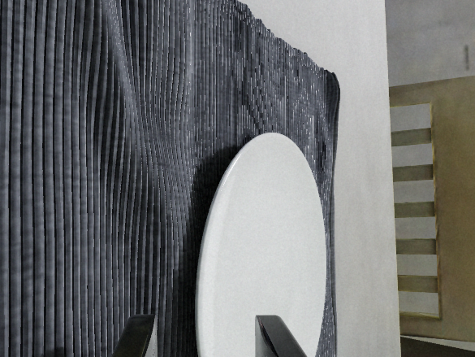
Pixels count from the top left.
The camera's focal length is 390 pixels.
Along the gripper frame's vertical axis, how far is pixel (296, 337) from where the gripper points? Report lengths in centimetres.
down by 4.0 centimetres
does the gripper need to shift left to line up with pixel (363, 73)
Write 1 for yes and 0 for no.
0
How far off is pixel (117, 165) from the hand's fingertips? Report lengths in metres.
0.057 metres
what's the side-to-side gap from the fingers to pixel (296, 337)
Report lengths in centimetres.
right by 5.4 centimetres
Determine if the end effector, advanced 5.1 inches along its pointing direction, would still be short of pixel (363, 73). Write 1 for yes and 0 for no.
1
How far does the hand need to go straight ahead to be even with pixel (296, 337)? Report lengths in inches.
4.5 inches
